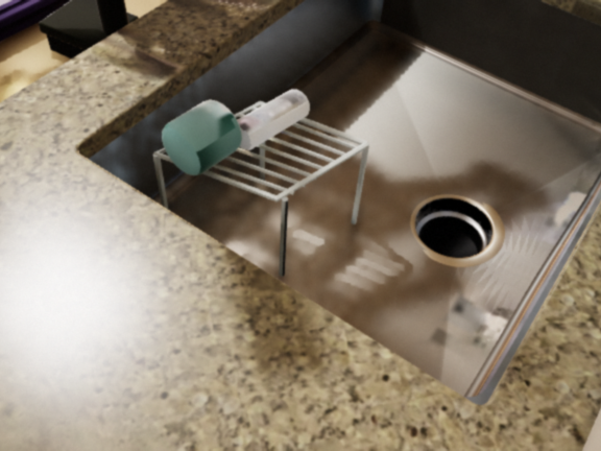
How long would a straight line from the spot at 31,404 to the dish brush seen at 200,137 be (cm)? Digits only.
25.0
Give the depth of the sink rack seen at 363,146 relative to the camera. In cm, please. Digits only.
64.7
Let me know the depth of the spot at 160,28. In cm, please. Digits only.
69.3
Of the spot at 477,111 and the dish brush seen at 200,137, which is a longer way from the camera?
spot at 477,111
closest to cam between the spot at 89,400 and the spot at 88,246?
spot at 89,400
